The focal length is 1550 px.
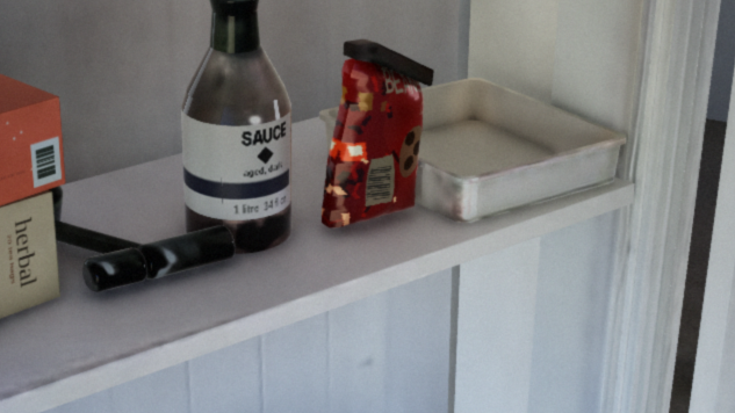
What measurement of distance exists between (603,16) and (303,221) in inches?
12.44

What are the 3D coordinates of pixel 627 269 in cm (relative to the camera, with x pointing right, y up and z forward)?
(24.0, -5.8, 141.6)

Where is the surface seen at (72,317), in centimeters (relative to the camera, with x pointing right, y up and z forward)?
(-21.7, -8.2, 114.7)

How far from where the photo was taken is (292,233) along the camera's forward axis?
127.2cm

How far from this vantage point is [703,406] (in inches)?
58.72

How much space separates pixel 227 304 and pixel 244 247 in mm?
83

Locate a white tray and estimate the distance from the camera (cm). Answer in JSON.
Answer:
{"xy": [497, 154], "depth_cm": 141.0}

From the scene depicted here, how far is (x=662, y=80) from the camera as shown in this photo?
132.7cm

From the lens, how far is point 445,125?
147.2cm

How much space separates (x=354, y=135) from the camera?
4.075 ft

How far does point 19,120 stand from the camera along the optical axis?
3.611 ft

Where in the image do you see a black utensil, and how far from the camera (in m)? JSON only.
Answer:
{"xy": [128, 260], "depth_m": 1.176}

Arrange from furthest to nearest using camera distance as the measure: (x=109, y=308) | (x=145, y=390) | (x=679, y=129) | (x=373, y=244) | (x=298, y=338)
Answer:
(x=298, y=338) > (x=145, y=390) > (x=679, y=129) > (x=373, y=244) > (x=109, y=308)

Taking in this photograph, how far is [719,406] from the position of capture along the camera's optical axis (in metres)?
1.48

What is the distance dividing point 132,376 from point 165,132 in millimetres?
356

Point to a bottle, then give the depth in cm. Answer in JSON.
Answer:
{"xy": [250, 133], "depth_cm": 119.8}

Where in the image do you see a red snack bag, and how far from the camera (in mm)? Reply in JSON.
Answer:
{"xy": [379, 135], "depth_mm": 1248}

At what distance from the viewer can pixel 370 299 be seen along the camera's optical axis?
64.38 inches

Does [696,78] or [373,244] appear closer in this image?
[373,244]

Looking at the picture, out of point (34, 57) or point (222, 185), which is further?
point (34, 57)

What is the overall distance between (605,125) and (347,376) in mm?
447
